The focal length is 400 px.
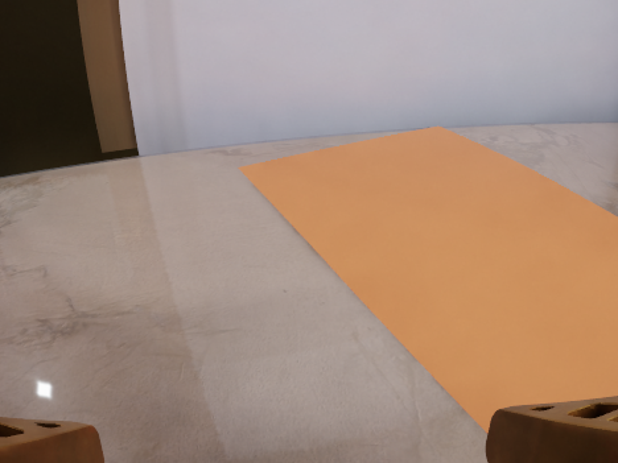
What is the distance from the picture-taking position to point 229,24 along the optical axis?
41.8 cm

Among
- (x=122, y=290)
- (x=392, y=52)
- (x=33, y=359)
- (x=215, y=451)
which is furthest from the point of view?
(x=392, y=52)

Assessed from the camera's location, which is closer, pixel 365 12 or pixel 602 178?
pixel 602 178

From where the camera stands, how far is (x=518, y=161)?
1.341ft

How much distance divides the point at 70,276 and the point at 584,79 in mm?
808

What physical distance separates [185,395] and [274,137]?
0.395m

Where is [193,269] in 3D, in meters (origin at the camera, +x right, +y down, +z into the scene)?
(-0.076, 0.026, 0.255)

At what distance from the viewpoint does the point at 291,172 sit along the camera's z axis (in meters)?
0.375

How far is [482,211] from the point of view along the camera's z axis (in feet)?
1.037

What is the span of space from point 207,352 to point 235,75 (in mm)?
365

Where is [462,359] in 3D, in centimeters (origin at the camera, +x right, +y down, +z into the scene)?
(8.2, 6.8, 19.3)

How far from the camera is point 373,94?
1.670 ft

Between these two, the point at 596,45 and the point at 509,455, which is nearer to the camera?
the point at 509,455

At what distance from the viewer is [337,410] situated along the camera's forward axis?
0.564 feet

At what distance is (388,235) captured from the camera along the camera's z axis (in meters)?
0.288

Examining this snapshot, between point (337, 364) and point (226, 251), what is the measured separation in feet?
0.391

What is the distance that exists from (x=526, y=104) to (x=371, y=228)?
0.468m

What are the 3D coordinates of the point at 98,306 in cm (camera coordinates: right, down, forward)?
(-13.0, 4.9, 22.0)

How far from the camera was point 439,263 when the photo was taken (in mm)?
261

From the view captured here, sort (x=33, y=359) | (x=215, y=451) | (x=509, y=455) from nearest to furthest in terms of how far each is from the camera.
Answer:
(x=509, y=455), (x=215, y=451), (x=33, y=359)

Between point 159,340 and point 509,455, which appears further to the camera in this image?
point 159,340

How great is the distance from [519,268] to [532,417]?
21.2 centimetres

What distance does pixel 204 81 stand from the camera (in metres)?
0.450
